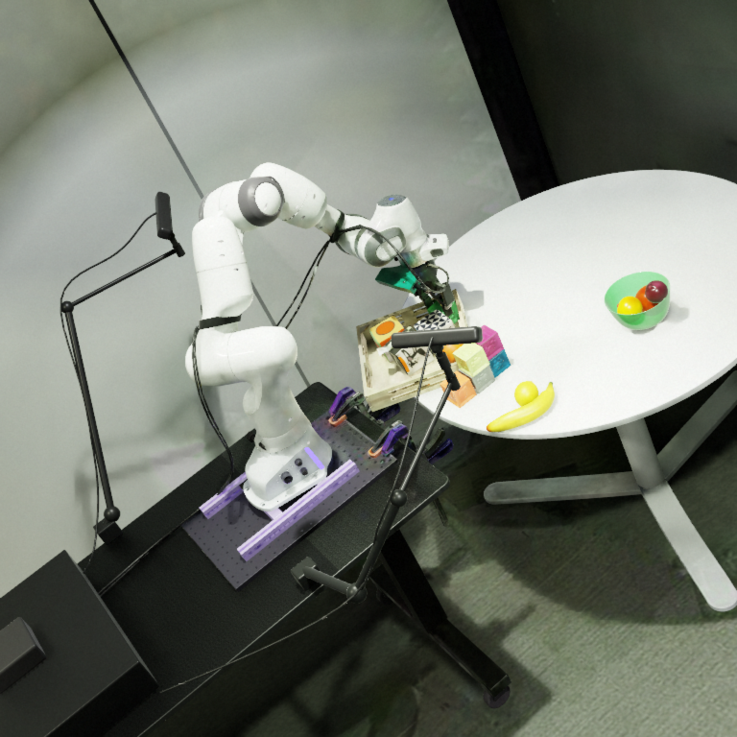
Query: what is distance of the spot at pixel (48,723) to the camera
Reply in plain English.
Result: Seen from the camera, the spot at pixel (48,723) lies at a depth of 2.30 m.
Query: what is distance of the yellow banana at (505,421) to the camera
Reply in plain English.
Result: Seen from the camera, the yellow banana at (505,421) lies at a depth of 2.59 m.
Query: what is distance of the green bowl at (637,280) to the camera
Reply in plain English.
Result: Seen from the camera, the green bowl at (637,280) lies at a depth of 2.72 m.
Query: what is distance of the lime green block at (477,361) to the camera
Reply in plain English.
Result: Seen from the camera, the lime green block at (477,361) lies at a depth of 2.70 m.
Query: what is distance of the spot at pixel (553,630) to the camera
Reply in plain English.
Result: Seen from the camera, the spot at pixel (553,630) lies at a depth of 3.07 m.
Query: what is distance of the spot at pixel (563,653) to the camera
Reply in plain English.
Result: Seen from the camera, the spot at pixel (563,653) lies at a depth of 3.01 m.
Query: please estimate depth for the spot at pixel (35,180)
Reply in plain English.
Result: The camera's distance to the spot at pixel (35,180) comes out to 3.08 m.
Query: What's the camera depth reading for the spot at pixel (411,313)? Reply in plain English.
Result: From the lens, the spot at pixel (411,313) is about 3.02 m away.
